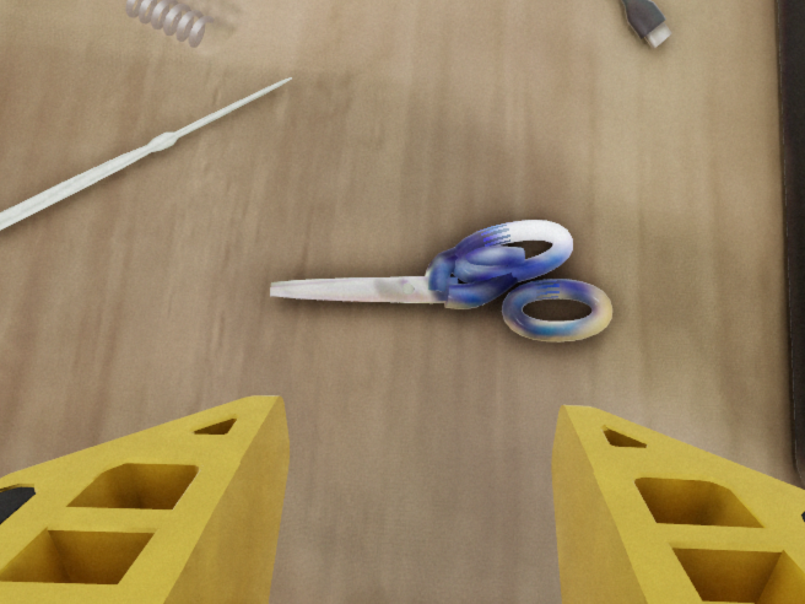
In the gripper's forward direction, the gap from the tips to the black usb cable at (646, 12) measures 9.3 inches.
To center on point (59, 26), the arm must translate left.
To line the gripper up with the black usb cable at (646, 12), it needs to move 3.7 inches right.
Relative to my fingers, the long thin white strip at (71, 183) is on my left.
